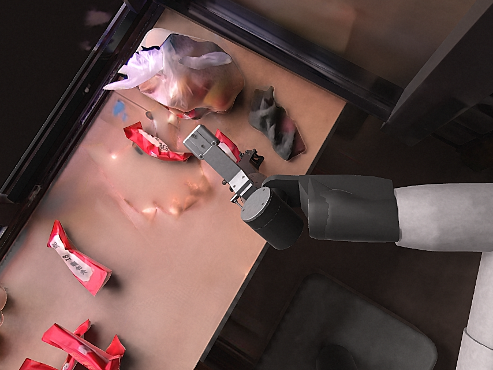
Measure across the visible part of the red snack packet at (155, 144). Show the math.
Physical span ≈ 14.4 cm
Opposite edges: (125, 127), (183, 161)
Span in pixels = √((183 − 125)² + (161 − 127)²) = 67 px
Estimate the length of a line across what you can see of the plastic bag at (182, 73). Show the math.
Physical span ≈ 22.8 cm
Opposite edges: (132, 55), (237, 94)
Span in pixels = √((237 − 132)² + (94 − 55)²) = 112 px
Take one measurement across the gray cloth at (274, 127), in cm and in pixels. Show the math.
Physical span ≈ 16.6 cm
Opposite edges: (253, 92), (292, 157)
Span in pixels = √((292 − 253)² + (157 − 92)²) = 76 px
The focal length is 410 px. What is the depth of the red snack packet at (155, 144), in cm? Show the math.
Depth = focal length × physical span / span in pixels = 410 × 14.4 / 67 = 88.1 cm
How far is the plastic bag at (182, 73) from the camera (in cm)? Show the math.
Depth = focal length × physical span / span in pixels = 410 × 22.8 / 112 = 83.5 cm
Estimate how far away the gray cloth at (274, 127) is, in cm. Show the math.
Depth = focal length × physical span / span in pixels = 410 × 16.6 / 76 = 89.6 cm
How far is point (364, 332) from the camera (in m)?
1.429
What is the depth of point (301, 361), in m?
1.431
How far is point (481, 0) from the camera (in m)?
0.445
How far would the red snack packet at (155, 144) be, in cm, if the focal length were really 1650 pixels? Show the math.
Depth = focal length × physical span / span in pixels = 1650 × 14.4 / 67 = 354.6 cm
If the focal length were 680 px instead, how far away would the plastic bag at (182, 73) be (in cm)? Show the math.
Depth = focal length × physical span / span in pixels = 680 × 22.8 / 112 = 138.4 cm
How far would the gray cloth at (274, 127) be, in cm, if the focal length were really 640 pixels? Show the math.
Depth = focal length × physical span / span in pixels = 640 × 16.6 / 76 = 139.8 cm
